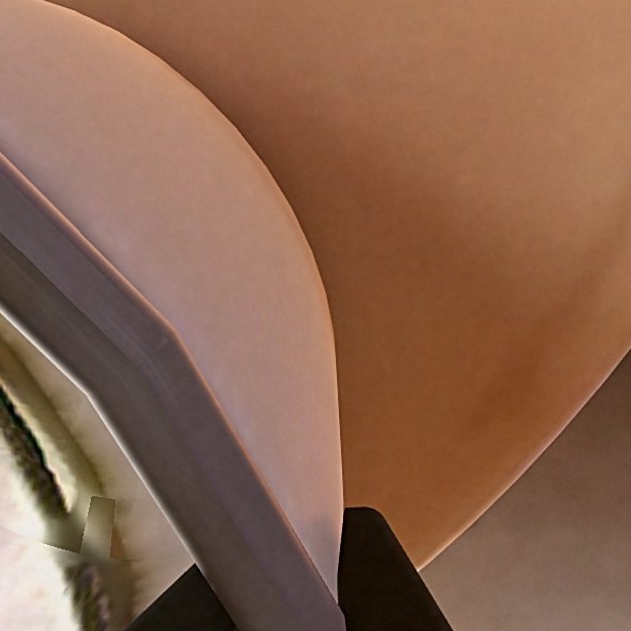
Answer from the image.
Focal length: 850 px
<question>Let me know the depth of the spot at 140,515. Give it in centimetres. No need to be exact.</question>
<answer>It's about 15 centimetres away.</answer>
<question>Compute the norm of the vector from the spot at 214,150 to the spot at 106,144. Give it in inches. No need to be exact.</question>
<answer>Approximately 1 inch.</answer>
